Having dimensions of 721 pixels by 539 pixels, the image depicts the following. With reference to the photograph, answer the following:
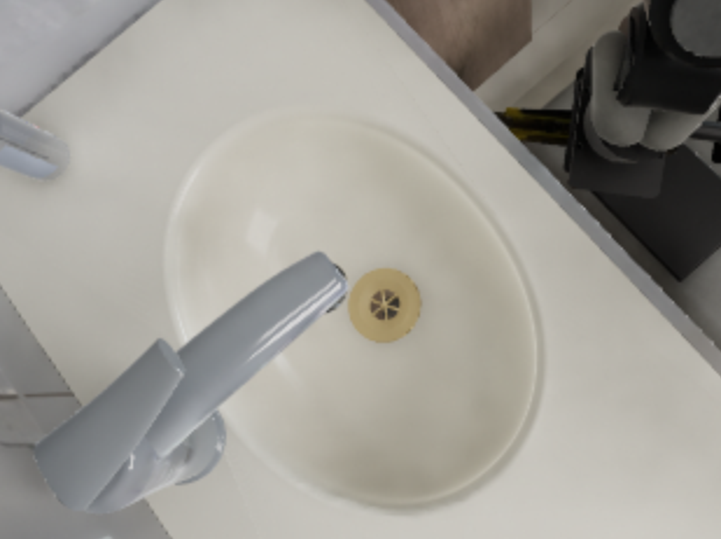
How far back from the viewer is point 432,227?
509 mm

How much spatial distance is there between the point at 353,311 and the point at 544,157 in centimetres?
56.9

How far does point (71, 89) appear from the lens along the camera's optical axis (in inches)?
19.63

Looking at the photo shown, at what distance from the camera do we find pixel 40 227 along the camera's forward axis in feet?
1.600

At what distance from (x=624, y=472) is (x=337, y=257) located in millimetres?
265

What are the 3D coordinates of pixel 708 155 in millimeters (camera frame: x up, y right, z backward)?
(166, 505, -917)

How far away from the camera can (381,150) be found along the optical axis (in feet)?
1.590

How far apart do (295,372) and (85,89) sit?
0.253 metres

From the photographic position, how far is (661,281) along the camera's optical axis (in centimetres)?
91.5

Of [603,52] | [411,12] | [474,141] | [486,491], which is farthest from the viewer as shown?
[411,12]

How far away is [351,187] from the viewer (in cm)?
52.8

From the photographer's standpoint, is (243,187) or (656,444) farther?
(243,187)

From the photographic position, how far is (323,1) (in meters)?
0.461

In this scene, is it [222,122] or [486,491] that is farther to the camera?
[222,122]

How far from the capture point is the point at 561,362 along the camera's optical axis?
0.390 meters

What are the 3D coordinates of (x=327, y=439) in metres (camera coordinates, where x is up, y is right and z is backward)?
(-0.118, -0.021, -0.485)

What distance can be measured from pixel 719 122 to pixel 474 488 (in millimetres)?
291
